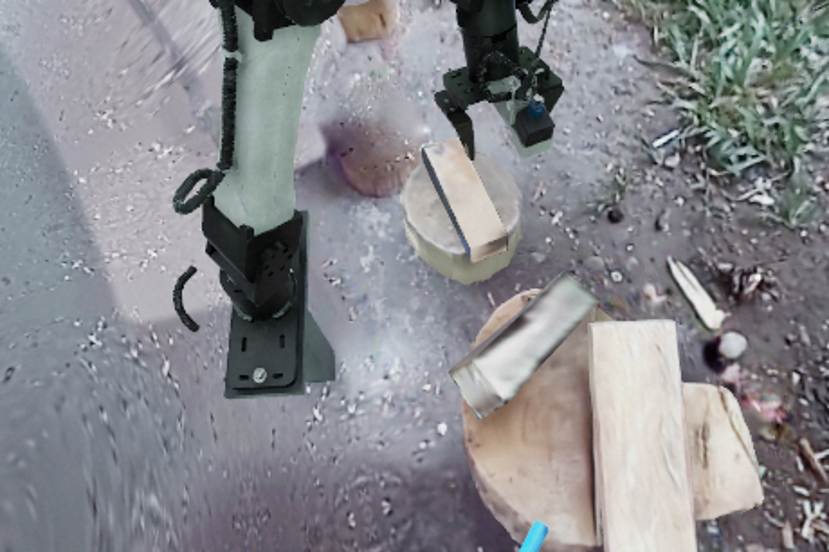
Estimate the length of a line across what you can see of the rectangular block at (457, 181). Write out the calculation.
Real size ≈ 18.1 cm
Edge pixels: (438, 142), (493, 256)
Size in the image = √((493 − 438)² + (256 − 142)²) = 127 px
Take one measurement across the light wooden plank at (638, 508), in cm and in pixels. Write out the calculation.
Real size ≈ 7.5 cm
Edge pixels: (602, 511), (693, 504)
Size in the image = √((693 − 602)² + (511 − 504)²) = 91 px
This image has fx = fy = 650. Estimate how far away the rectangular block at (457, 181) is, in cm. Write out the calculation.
Distance = focal length × real size / size in the image = 650 × 18.1 / 127 = 92.6 cm
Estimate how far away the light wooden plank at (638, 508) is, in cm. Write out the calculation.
Distance = focal length × real size / size in the image = 650 × 7.5 / 91 = 53.6 cm
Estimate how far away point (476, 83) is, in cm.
66.6
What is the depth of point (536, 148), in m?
0.649
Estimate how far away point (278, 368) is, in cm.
64.7
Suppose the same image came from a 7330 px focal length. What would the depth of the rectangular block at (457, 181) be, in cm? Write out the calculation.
Distance = focal length × real size / size in the image = 7330 × 18.1 / 127 = 1044.7 cm
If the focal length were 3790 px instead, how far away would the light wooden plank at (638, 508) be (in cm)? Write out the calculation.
Distance = focal length × real size / size in the image = 3790 × 7.5 / 91 = 312.4 cm
